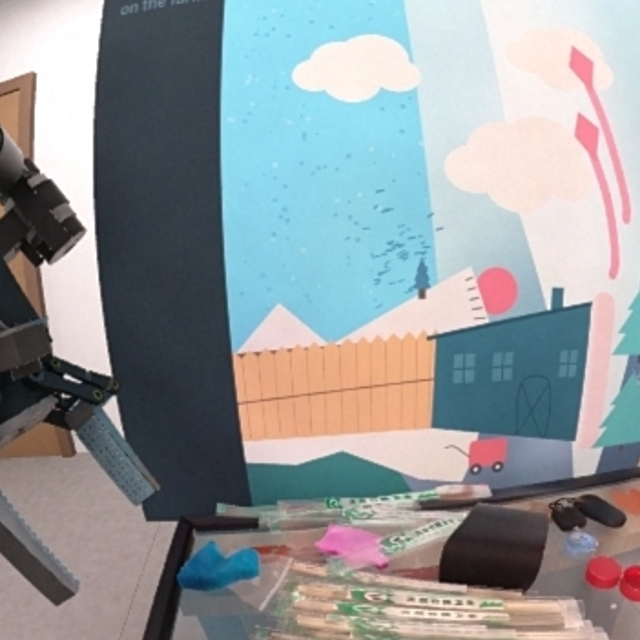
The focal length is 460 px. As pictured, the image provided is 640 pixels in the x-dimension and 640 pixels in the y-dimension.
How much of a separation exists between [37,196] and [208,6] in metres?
0.34

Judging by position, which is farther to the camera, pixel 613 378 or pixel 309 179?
pixel 613 378

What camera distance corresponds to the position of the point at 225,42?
1.160 ft

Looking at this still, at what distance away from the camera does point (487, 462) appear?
42.6cm

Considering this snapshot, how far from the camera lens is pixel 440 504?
1.335 ft

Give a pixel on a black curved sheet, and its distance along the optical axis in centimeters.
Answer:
(476,540), 29.7 centimeters

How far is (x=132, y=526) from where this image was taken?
1.63m

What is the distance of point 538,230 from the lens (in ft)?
1.28

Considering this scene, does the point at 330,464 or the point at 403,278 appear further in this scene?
the point at 330,464

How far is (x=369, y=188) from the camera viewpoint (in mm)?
380

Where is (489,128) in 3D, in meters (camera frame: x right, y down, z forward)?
(0.146, -0.179, 0.374)

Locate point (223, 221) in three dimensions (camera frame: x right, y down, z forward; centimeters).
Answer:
(-8.2, -8.5, 38.0)

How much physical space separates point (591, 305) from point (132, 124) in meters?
0.46

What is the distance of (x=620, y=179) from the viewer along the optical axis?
383 millimetres

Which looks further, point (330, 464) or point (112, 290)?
point (330, 464)

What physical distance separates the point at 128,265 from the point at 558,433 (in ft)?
1.49

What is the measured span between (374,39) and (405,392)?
0.33 meters

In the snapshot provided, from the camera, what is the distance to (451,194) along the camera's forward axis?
0.38 m
